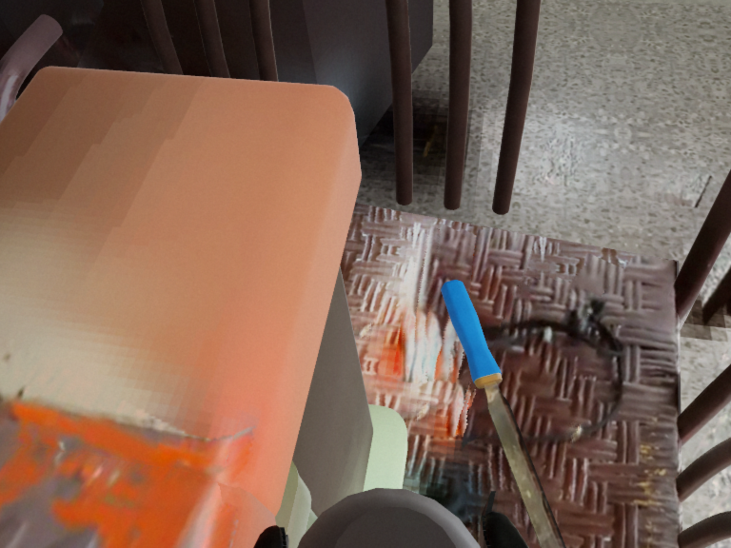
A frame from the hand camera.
Depth to the blue handled file @ (486, 366), please. Use a full sentence.
=> Relative to the camera, the blue handled file @ (486, 366) sits at a depth of 46.7 centimeters.
What depth does the camera see the spot at (167, 526) at? Use a full sentence.
=> The estimated depth of the spot at (167, 526) from the camera is 11.7 centimeters.
Distance between the blue handled file @ (486, 366) and the spot at (190, 231) please
Use a full sentence.
=> From the blue handled file @ (486, 366) to the spot at (190, 231) it is 35.3 centimeters.
Tell me how far into the scene the spot at (190, 231) sits, measured from the camera. Use a full sentence.
=> The picture puts the spot at (190, 231) at a depth of 15.6 centimeters.
What's the camera depth reading for the spot at (32, 232)? Use a full sentence.
=> The camera sees the spot at (32, 232) at a depth of 16.0 centimeters.
How far away from the viewer does the spot at (401, 128) sit? Use a full sentence.
=> From the lens, the spot at (401, 128) is about 53.0 centimeters away.
Depth check: is the spot at (90, 395) in front of the spot at (154, 249) from the camera's point of view?
=> yes
What's the distance to the spot at (217, 496) from the camera position? Use a full sentence.
=> The distance between the lens and the spot at (217, 496) is 12.3 centimeters.
